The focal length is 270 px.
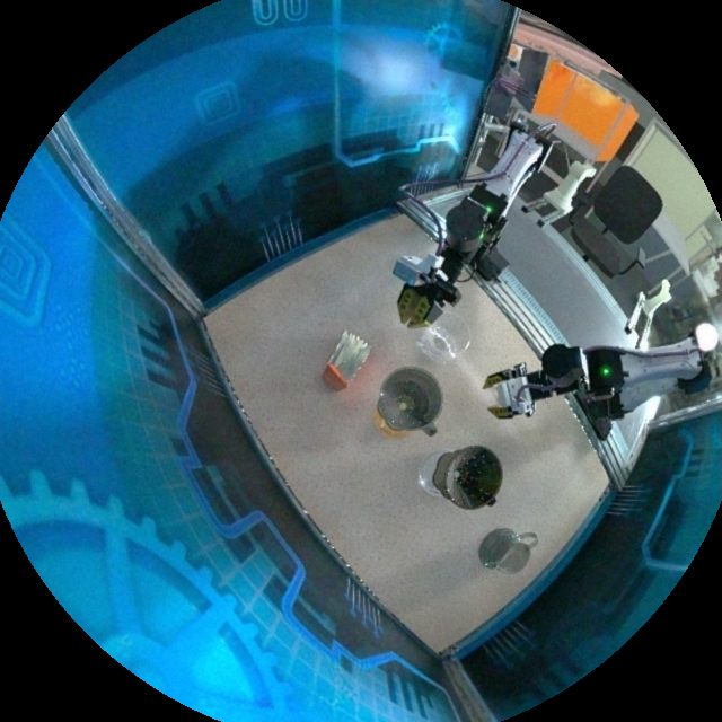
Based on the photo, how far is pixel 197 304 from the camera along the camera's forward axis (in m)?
0.61

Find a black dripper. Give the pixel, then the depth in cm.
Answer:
(466,493), 39.1 cm

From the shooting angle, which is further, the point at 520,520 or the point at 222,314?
the point at 222,314

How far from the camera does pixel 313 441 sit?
54.7 cm

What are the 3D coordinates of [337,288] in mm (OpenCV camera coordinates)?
(-60, -189, 674)

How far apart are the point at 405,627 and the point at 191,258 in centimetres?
104.1

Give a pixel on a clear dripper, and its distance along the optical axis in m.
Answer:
(456, 335), 0.583 m

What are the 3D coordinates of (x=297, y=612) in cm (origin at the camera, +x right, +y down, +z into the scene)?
(-8.0, 31.5, 22.2)

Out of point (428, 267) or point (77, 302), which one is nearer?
point (77, 302)

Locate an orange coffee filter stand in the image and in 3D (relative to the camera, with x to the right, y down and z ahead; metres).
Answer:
(341, 381), at (-0.035, 0.037, 0.471)

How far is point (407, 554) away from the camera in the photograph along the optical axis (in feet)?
1.54

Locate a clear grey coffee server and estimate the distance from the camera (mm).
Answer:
[516, 553], 439 mm

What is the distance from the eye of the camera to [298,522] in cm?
46.4

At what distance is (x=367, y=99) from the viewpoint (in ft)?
1.32

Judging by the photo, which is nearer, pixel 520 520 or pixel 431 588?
pixel 431 588

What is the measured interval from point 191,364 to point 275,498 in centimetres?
31.3

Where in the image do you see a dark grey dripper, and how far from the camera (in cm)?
(422, 402), 45.8 cm

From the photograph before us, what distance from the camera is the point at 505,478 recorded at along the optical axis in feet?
1.72

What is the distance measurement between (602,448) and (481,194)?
0.80 metres

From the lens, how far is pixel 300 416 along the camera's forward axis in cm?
56.4

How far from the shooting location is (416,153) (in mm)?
636

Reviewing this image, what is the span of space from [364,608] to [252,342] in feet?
2.16
